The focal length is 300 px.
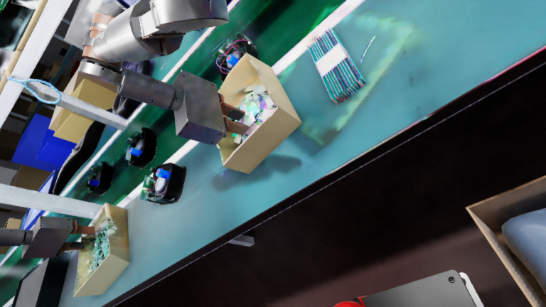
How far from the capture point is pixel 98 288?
0.921m

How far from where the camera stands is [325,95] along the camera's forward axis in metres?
0.592

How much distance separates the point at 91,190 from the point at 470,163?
1518 millimetres

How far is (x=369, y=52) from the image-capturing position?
553mm

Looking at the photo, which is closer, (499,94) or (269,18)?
(269,18)

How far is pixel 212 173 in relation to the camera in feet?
2.514

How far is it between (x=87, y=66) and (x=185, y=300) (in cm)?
177.3

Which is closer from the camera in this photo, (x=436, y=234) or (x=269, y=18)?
(x=269, y=18)

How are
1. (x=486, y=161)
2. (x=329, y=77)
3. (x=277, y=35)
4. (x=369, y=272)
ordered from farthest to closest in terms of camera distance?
(x=369, y=272) → (x=486, y=161) → (x=277, y=35) → (x=329, y=77)

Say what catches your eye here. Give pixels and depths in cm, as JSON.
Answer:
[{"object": "cardboard box", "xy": [257, 142], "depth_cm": 59.9}]

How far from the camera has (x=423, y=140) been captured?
1198 mm

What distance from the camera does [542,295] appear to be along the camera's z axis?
2.699 feet

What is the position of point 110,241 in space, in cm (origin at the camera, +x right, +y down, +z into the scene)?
(-47.9, 26.1, 87.2)

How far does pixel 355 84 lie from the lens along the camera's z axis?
529mm

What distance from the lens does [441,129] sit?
1165 mm

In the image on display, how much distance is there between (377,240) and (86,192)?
1375 millimetres

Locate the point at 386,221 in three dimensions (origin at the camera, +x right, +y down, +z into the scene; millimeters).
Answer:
(455, 272, 1186)

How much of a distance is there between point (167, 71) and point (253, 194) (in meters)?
0.877
